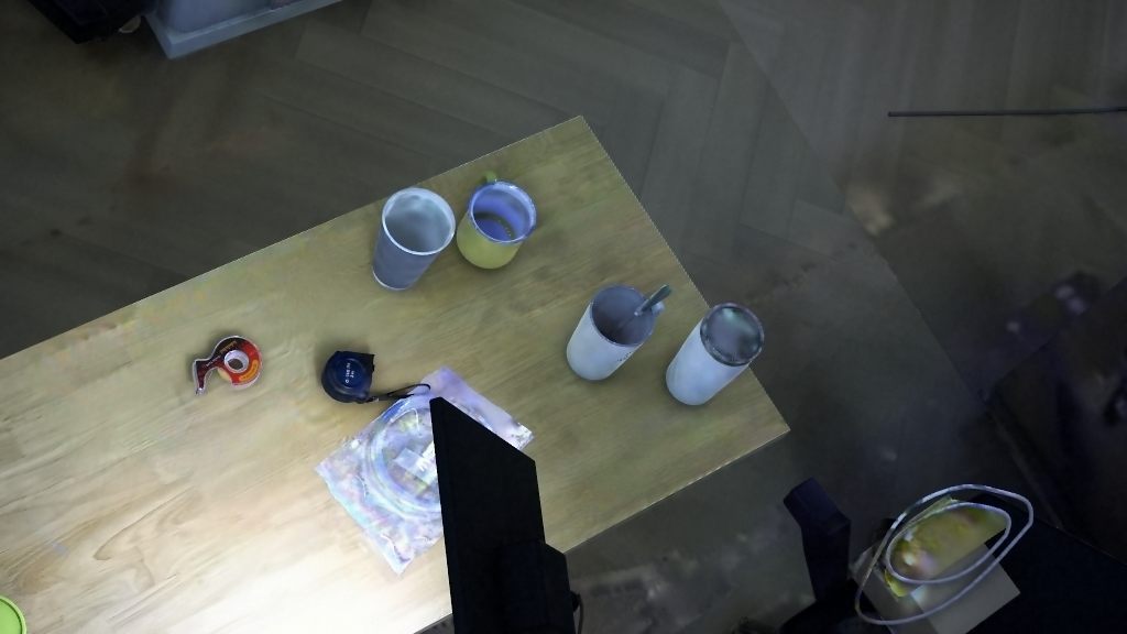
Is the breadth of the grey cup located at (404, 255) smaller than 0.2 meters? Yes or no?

yes

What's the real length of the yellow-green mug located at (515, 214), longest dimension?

0.1 meters

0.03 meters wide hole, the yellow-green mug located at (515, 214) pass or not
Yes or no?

no

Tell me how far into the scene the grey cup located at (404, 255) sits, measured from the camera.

2.4 meters

